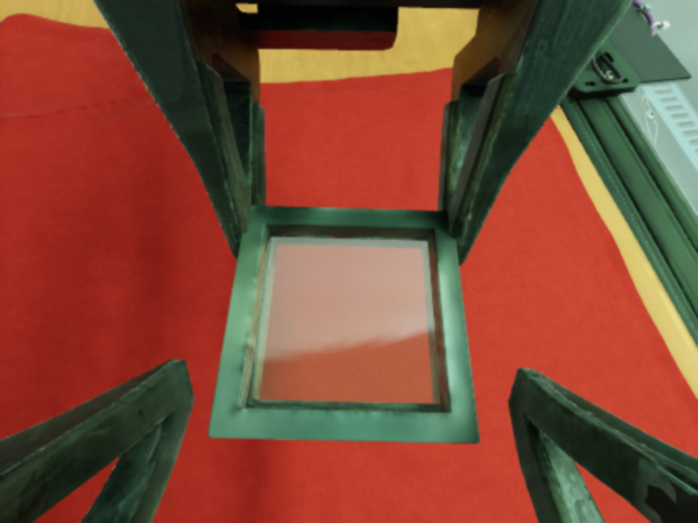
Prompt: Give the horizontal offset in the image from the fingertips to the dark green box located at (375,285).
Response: right by 0.3 inches

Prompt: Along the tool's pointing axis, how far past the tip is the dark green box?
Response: approximately 1.0 inches

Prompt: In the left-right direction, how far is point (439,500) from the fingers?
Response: right by 2.1 inches

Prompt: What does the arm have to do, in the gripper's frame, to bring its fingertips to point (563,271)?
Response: right by 6.5 inches / down by 1.8 inches / forward by 6.5 inches

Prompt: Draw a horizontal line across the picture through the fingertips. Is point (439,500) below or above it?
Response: below

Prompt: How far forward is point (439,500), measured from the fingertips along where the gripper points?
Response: approximately 2.0 inches

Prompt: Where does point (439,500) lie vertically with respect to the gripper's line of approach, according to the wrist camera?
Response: down by 5.6 inches

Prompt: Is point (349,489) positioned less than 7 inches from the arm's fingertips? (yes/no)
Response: yes

